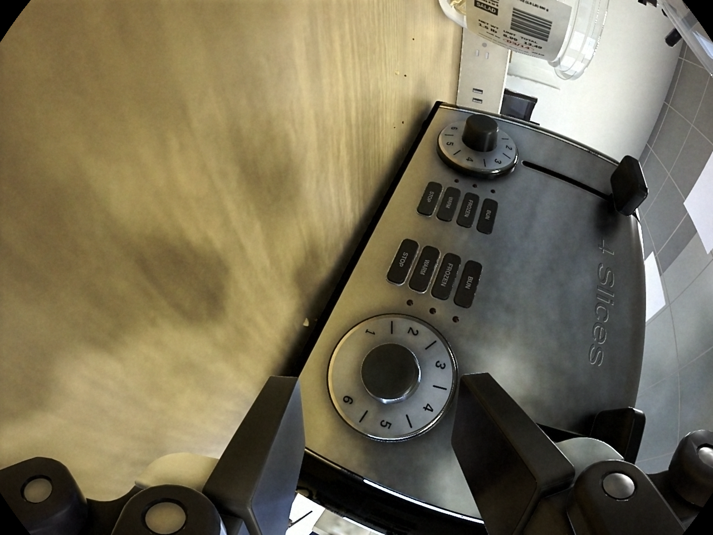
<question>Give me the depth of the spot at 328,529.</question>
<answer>53.0 cm</answer>
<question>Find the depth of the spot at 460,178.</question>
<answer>15.0 cm</answer>
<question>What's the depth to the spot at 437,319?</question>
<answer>11.7 cm</answer>
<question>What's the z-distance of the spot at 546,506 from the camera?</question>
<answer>2.3 cm</answer>
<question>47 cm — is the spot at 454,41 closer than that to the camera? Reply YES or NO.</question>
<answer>YES</answer>
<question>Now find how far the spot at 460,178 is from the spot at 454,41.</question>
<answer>19.7 cm</answer>
